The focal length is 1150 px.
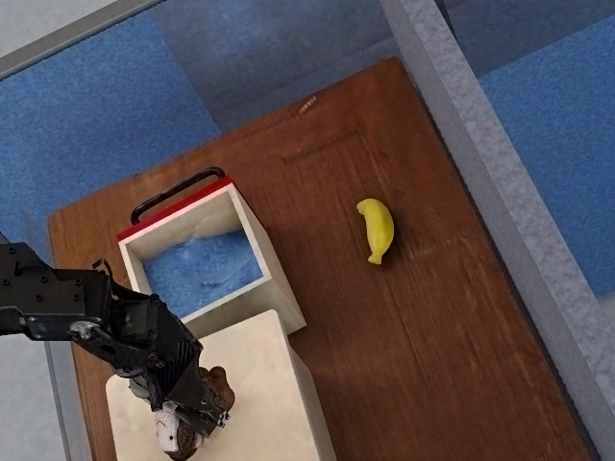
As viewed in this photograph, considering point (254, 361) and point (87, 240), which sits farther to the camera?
point (87, 240)

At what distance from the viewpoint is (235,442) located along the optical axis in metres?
0.851

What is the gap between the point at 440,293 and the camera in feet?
3.210

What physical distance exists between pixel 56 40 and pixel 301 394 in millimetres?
534

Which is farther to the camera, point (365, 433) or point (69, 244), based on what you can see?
point (69, 244)

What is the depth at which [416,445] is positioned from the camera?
0.913 meters

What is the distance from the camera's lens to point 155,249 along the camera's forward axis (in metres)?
1.029

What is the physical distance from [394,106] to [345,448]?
34.8 centimetres

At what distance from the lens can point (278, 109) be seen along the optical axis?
1153mm

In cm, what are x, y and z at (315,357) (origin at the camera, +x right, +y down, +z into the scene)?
(0.7, 10.9, 98.6)

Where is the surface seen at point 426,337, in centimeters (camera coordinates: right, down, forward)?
(9.9, 8.9, 96.1)

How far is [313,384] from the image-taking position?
96.7cm

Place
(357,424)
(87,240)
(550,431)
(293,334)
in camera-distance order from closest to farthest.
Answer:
1. (550,431)
2. (357,424)
3. (293,334)
4. (87,240)

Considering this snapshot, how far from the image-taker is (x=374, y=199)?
3.392ft

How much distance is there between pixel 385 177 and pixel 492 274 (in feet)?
0.496

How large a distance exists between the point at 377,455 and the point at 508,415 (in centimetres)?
10.9

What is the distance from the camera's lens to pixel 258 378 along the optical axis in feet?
2.866
